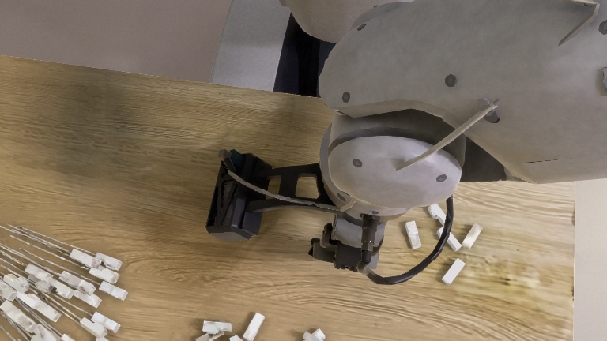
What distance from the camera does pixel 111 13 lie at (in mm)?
1663

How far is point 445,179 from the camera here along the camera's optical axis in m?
0.302

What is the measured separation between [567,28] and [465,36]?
0.143ft

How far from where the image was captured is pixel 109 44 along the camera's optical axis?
161.9 cm

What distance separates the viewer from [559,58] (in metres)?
0.218

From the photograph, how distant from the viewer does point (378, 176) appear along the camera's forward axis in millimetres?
302

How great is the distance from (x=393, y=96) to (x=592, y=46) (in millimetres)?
88

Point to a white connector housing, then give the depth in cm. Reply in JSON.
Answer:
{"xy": [222, 327], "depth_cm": 54.7}

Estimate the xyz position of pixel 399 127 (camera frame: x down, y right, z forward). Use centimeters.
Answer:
(-2.2, 4.8, 29.4)

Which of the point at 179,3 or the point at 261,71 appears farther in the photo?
the point at 179,3

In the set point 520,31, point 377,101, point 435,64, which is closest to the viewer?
point 520,31

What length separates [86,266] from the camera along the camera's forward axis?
586 mm

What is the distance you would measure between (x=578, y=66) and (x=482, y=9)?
52 millimetres

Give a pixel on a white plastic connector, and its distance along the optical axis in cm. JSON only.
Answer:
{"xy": [412, 237], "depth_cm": 58.5}

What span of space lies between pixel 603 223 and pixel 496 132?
1243 mm

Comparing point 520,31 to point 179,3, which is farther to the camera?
point 179,3

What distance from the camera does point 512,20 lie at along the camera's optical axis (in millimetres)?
236

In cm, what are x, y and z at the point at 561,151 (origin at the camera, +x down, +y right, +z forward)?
(-0.8, 11.1, 25.4)

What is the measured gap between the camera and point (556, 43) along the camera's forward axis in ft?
0.720
